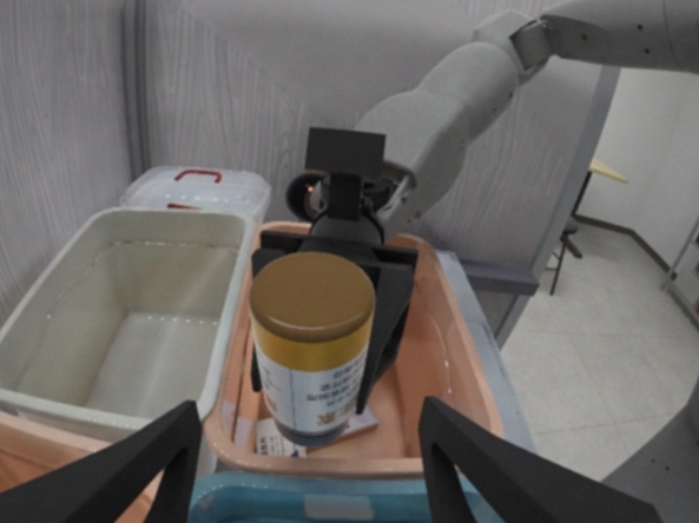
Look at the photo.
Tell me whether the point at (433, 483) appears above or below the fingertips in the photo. below
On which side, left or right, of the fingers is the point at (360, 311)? right
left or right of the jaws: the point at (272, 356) left
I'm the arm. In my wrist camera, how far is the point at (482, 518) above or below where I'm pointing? 0.16 metres down
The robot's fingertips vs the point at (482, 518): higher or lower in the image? higher
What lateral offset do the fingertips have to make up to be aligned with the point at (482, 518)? 0.12 metres to the right
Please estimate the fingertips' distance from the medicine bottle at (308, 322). about 0.04 metres
